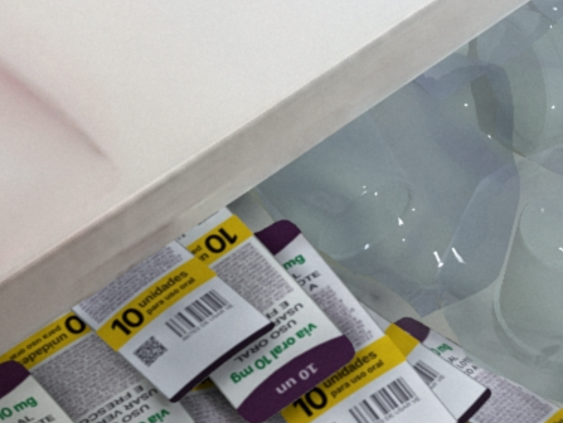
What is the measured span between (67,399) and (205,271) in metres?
0.061

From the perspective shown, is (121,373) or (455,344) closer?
(121,373)

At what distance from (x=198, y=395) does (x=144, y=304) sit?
35 mm

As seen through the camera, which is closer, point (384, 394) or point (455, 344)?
point (384, 394)

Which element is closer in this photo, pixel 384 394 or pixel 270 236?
pixel 384 394

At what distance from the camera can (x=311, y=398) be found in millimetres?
670

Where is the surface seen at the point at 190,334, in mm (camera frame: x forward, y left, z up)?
(681, 28, -38)

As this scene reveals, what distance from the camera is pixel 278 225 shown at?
714 mm

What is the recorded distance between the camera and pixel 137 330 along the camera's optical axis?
687 millimetres

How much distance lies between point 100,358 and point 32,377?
2.3 cm

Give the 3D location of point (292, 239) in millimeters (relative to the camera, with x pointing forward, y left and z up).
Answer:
(709, -4, -9)

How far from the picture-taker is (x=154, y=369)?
67.6 centimetres

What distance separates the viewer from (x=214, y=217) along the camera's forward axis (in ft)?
2.353

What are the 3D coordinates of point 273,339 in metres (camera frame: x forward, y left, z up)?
(0.681, 0.002, -0.040)

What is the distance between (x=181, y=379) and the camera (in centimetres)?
67.0

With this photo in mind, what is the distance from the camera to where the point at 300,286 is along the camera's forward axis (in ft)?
2.265

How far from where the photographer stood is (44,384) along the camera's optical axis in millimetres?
685

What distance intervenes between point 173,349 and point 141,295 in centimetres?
2.7

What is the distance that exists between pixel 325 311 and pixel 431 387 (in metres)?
0.040

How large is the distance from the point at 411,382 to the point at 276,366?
42 millimetres

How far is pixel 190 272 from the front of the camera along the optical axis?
699 mm
